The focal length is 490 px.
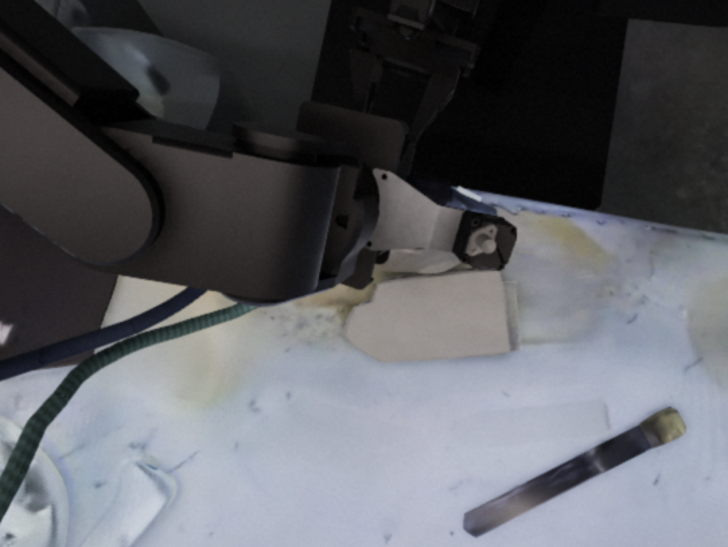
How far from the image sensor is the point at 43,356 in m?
0.269

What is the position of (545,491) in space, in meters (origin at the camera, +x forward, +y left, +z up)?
(0.457, -0.165, -0.198)

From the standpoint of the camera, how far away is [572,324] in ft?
1.553

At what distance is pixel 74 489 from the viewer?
0.464 meters

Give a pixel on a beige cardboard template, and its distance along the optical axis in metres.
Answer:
(416, 309), 0.471 metres

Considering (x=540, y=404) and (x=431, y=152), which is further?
(x=431, y=152)

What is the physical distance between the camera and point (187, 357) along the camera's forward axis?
0.474m

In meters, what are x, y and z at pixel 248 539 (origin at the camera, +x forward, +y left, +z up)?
(0.458, 0.108, -0.246)

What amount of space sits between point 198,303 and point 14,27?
33.5 centimetres

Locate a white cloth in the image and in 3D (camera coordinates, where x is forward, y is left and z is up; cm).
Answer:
(116,530), at (44.4, 22.5, -23.2)

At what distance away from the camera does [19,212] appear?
0.568 feet

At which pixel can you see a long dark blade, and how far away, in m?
(614, 454), 0.459 m

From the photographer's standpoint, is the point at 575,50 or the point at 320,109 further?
the point at 575,50

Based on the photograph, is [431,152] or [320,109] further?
[431,152]

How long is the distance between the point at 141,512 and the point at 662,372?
1.623ft

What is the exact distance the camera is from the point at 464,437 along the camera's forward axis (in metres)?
0.465

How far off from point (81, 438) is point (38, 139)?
1.307 feet

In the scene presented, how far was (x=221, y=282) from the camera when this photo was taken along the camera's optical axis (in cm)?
20.0

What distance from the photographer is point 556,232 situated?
1.581 feet

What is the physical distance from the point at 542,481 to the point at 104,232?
17.03 inches
